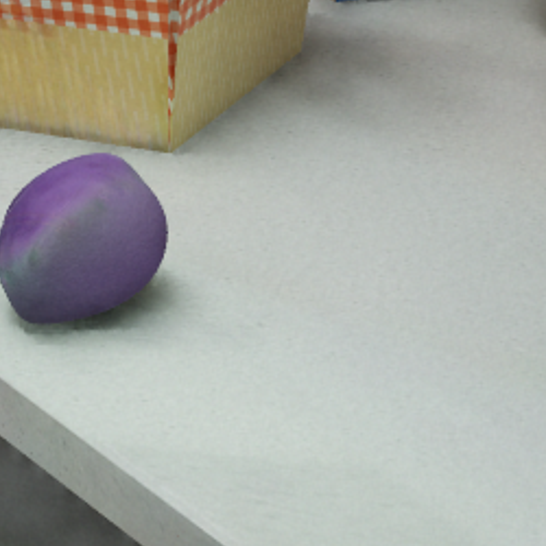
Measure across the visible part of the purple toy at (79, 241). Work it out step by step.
Real size ≈ 6.3 cm
Opposite edges: (43, 170), (112, 307)
Size in pixels = sqrt((112 - 43)^2 + (307 - 170)^2) = 153 px
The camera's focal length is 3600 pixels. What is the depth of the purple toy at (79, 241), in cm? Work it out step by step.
Depth = focal length * real size / size in pixels = 3600 * 6.3 / 153 = 148.2 cm
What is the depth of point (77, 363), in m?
1.44
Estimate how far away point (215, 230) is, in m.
1.56
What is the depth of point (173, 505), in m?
1.32
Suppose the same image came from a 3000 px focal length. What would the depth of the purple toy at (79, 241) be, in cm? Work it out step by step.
Depth = focal length * real size / size in pixels = 3000 * 6.3 / 153 = 123.5 cm
